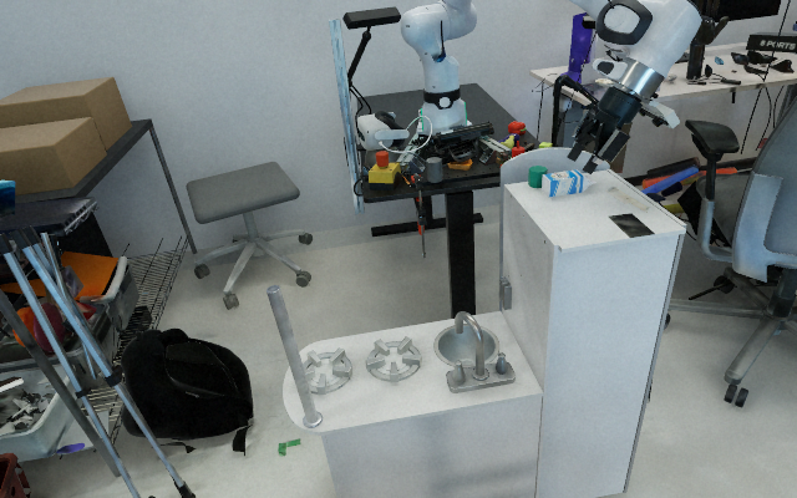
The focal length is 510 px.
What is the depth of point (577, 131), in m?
1.106
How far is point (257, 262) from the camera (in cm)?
259.6
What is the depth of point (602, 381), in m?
1.136
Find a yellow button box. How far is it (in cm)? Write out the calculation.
Position in the image: (390, 179)
Endpoints: (385, 150), (385, 190)
Apparent size = 190 - 150 = 40 px
Real size ≈ 11.2 cm
Depth = focal length * real size / apparent size = 510 * 11.2 / 40 = 142.8 cm
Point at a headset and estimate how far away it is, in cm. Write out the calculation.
Position in the image: (367, 131)
Endpoints: (358, 133), (400, 127)
Apparent size = sqrt((400 - 358)^2 + (133 - 127)^2) = 42 px
Real size ≈ 13.3 cm
Depth = focal length * real size / apparent size = 510 * 13.3 / 42 = 161.5 cm
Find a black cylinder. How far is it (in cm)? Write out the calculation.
Position in the image: (486, 131)
Endpoints: (414, 144), (493, 127)
Apparent size = sqrt((493 - 414)^2 + (144 - 127)^2) = 81 px
Real size ≈ 25.2 cm
Depth = focal length * real size / apparent size = 510 * 25.2 / 81 = 158.7 cm
